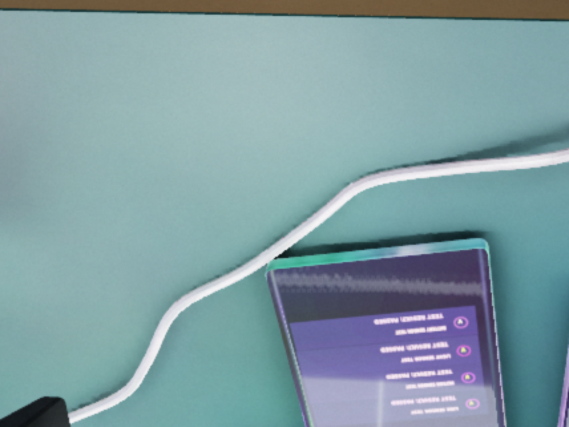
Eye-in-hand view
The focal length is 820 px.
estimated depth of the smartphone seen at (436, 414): 295 mm.
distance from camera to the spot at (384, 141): 250 mm.
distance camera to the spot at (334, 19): 232 mm.
